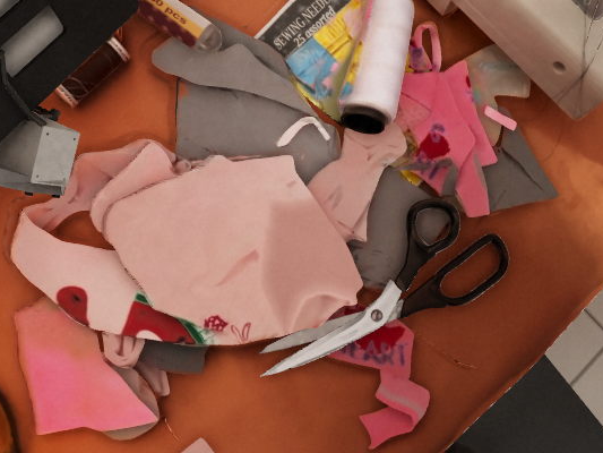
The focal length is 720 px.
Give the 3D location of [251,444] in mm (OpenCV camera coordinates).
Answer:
(-36, 156, 516)

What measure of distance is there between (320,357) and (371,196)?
0.126m

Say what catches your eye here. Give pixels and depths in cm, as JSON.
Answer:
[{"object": "pink fabric strip", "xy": [384, 355], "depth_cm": 53.1}, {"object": "grey fabric scrap", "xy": [519, 170], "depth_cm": 56.6}, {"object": "grey cloth", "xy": [233, 80], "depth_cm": 53.9}, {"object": "large pale pink cloth", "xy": [186, 274], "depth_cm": 50.2}, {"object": "thin pale pink offcut", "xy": [321, 129], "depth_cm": 54.7}, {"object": "large white thread spool", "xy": [371, 83], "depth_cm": 52.5}]

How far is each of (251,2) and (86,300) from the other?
0.869 feet

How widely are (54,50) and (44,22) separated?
1.5cm

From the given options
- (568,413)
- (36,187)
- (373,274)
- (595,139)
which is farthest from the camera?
(568,413)

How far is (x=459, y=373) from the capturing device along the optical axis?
21.32 inches

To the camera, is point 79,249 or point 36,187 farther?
point 79,249

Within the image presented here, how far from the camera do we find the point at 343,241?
0.534m

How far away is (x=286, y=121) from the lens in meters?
0.545

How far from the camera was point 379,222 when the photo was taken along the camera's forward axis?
545 mm

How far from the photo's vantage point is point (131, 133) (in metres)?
0.545

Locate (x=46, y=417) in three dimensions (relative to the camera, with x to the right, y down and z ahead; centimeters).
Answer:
(-17.4, 13.1, 49.5)

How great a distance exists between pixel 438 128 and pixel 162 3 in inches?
9.01

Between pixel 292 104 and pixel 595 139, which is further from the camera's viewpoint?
pixel 595 139

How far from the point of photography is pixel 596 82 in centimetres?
50.8

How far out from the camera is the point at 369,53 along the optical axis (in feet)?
1.745

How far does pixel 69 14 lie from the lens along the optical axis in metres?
0.367
